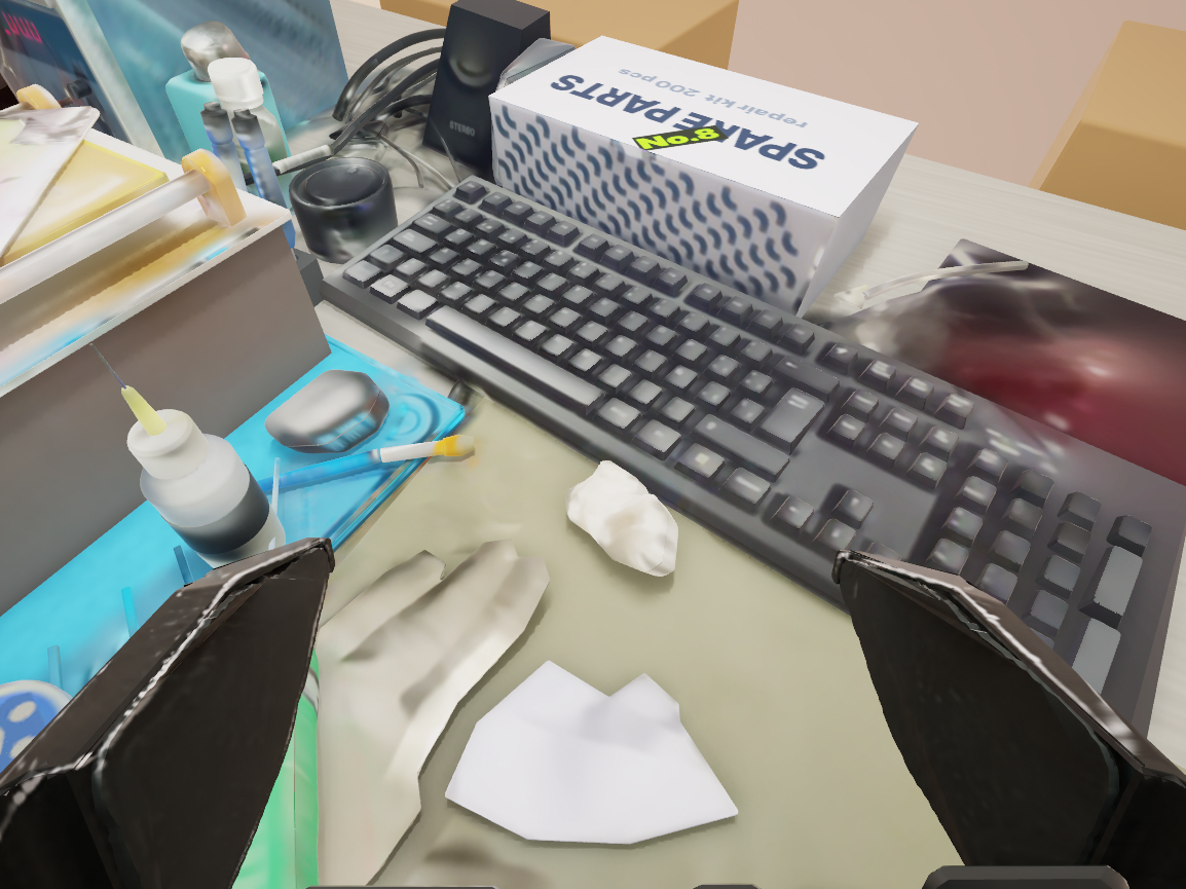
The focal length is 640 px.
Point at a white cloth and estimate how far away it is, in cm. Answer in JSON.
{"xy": [651, 774], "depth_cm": 23.2}
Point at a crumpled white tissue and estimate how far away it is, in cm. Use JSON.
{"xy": [631, 522], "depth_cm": 27.5}
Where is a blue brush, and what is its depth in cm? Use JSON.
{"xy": [363, 457], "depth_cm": 31.6}
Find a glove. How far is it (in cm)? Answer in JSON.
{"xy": [367, 709], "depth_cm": 24.3}
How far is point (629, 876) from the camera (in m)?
0.217
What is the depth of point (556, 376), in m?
0.343
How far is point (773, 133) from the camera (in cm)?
39.0
